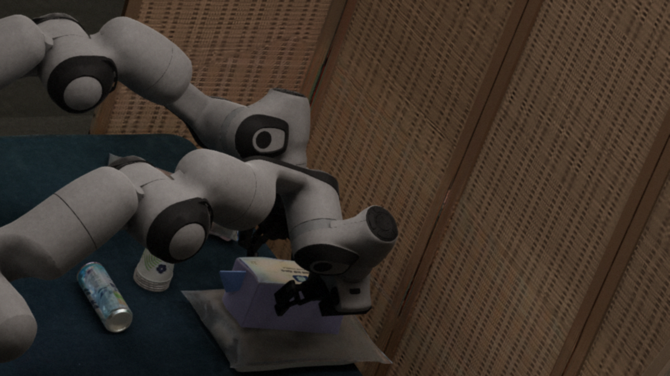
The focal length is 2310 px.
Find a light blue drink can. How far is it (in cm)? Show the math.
Pixel: (118, 316)
Edges: (91, 304), (117, 289)
Apparent span = √((117 - 91)² + (304 - 289)²) = 30 px
True span ≈ 5.4 cm
Distance = focal length × true span / apparent span = 2310 × 5.4 / 30 = 415.8 cm
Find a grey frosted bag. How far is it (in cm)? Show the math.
Pixel: (255, 354)
Edges: (204, 325), (392, 362)
Apparent span = √((392 - 204)² + (362 - 325)²) = 192 px
True span ≈ 36.3 cm
Distance = focal length × true span / apparent span = 2310 × 36.3 / 192 = 436.7 cm
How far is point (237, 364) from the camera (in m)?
4.153
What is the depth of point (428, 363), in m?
4.684
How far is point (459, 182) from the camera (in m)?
4.566
